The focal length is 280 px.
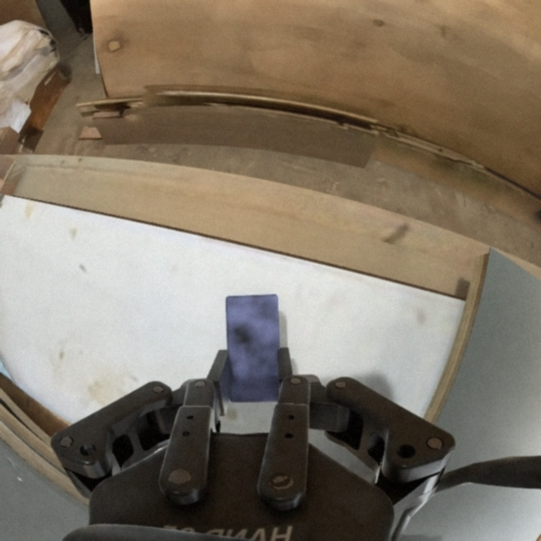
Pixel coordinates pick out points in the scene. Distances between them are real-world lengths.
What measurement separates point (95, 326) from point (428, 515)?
1.077 ft

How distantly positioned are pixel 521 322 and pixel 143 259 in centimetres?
32.1

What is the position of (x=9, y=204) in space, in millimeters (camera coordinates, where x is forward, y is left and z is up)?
(225, 309, 78)

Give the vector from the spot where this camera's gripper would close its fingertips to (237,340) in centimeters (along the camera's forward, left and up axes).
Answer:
(-0.5, 0.9, 1.6)

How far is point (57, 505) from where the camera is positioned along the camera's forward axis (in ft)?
0.29

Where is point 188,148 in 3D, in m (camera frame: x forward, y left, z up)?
(1.087, 0.348, 0.521)

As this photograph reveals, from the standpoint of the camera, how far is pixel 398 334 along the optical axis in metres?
0.20

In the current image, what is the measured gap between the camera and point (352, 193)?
3.407 ft

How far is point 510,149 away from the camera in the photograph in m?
0.77

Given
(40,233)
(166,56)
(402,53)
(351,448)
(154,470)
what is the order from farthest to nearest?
(166,56), (402,53), (40,233), (351,448), (154,470)

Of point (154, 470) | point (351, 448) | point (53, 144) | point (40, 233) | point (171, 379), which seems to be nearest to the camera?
point (154, 470)

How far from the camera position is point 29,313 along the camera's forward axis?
205 mm

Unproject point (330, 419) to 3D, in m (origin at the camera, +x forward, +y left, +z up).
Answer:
(0.103, -0.025, -0.062)

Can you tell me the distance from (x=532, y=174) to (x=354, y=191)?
853mm

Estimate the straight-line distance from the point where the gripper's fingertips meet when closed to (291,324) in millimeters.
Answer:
51

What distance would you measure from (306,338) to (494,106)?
44.60 inches

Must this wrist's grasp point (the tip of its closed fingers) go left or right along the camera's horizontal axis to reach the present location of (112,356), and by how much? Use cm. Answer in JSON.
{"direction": "left", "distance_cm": 12.1}

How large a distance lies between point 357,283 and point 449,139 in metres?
1.05

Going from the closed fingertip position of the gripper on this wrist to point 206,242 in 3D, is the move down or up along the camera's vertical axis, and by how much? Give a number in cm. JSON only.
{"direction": "up", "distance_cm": 7.6}

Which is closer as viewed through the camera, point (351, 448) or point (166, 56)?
point (351, 448)

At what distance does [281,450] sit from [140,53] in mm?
1336

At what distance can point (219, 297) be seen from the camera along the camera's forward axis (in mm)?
204

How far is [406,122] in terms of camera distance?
0.87 metres

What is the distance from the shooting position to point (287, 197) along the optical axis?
257 millimetres

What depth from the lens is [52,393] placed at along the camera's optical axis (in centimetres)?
19.4

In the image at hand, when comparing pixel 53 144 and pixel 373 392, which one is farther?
pixel 53 144

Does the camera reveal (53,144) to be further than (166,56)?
Yes
